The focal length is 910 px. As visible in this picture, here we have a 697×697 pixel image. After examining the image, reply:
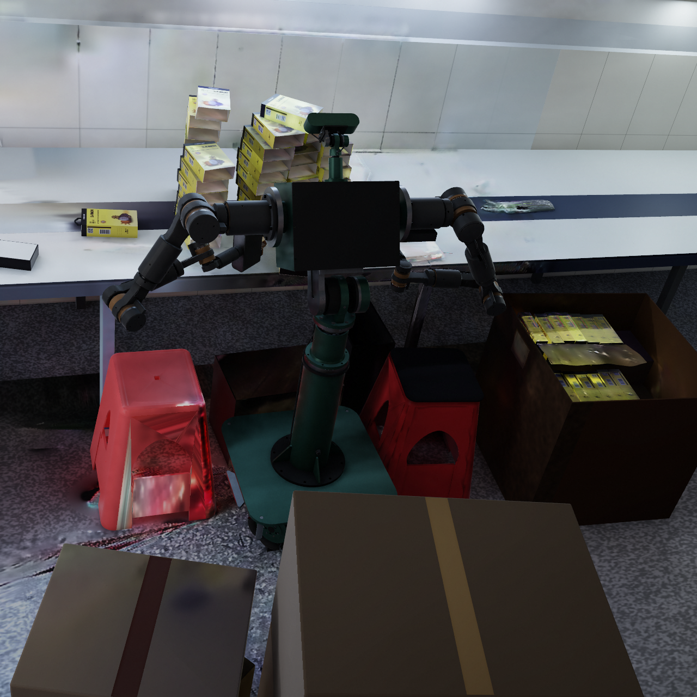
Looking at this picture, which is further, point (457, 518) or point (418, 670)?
point (457, 518)

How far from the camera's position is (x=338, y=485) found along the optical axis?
2.96 metres

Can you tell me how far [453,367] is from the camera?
3.19 metres

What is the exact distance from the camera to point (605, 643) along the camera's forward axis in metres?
1.67

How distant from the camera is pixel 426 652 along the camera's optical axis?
5.214ft

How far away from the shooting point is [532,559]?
1.80 meters

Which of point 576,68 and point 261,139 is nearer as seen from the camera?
point 261,139

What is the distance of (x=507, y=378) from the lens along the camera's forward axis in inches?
132.38

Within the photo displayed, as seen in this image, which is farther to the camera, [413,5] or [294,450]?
[413,5]

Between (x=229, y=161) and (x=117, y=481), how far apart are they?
108.6 cm

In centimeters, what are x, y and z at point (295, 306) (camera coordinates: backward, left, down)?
(-419.3, 24.4, -19.2)

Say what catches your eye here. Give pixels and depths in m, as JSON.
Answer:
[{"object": "black white box", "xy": [17, 254], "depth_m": 2.817}, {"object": "red plastic stool", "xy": [164, 406], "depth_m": 2.823}]

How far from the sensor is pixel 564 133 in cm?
425.7

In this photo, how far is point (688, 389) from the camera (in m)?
3.33

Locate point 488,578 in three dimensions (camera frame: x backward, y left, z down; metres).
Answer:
(-1.746, -0.269, 0.440)

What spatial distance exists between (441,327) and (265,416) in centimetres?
134.5

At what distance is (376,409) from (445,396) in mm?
336

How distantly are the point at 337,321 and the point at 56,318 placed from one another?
1698 mm
